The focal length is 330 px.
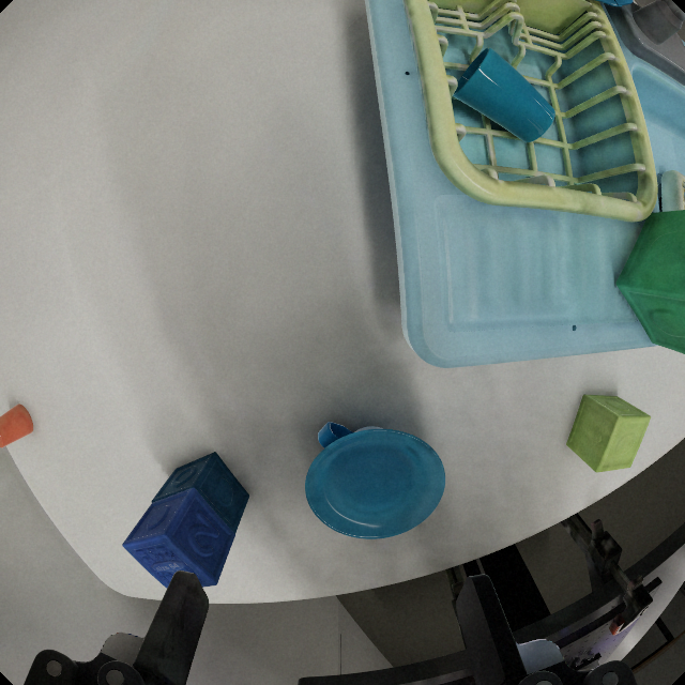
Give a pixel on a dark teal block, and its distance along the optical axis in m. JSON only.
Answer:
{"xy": [199, 475], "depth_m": 0.224}

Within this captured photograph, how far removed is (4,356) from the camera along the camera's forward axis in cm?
24.5

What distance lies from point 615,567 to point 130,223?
59.4 centimetres

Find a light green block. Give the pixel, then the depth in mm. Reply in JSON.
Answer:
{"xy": [609, 426], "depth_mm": 204}

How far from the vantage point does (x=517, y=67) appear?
14.9 cm

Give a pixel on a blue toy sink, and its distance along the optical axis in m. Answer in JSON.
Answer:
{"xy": [557, 298], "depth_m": 0.130}

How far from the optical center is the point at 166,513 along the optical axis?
18.6 cm

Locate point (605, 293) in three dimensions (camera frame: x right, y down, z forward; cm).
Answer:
(13.5, -2.5, 13.0)

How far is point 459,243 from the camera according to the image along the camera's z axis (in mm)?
126

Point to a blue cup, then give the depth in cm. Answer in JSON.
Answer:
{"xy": [492, 96], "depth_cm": 12.7}

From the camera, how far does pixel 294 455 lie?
0.260m

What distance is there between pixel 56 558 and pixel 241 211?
56.0 centimetres

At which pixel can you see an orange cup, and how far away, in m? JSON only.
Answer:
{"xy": [18, 415], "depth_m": 0.244}

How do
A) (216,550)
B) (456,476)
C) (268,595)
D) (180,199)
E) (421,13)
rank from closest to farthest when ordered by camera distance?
(421,13)
(216,550)
(180,199)
(456,476)
(268,595)

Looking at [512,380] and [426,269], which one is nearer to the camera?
[426,269]

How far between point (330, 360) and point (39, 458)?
1.354ft

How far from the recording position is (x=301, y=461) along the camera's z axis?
0.262 metres

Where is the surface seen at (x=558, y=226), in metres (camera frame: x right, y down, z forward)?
(0.100, -0.054, 0.123)

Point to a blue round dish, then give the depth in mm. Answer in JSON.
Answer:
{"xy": [399, 495], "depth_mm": 217}

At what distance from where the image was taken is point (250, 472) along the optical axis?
26.6 cm

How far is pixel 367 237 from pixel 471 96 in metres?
0.118

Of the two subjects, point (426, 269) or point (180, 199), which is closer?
point (426, 269)

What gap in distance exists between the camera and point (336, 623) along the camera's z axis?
115.1 centimetres
